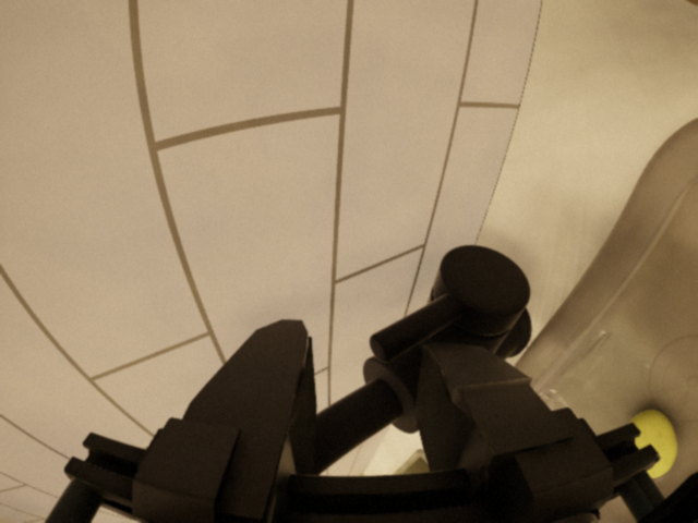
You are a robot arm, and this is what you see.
Depth reading at the spot at (462,254), in mm? Leave out the unit.
93
I want the one farther from the camera, the spot at (611,393) or the spot at (443,303).
spot at (611,393)
How far from the spot at (462,254) is the spot at (611,393), in mm? Leave out the unit.
163
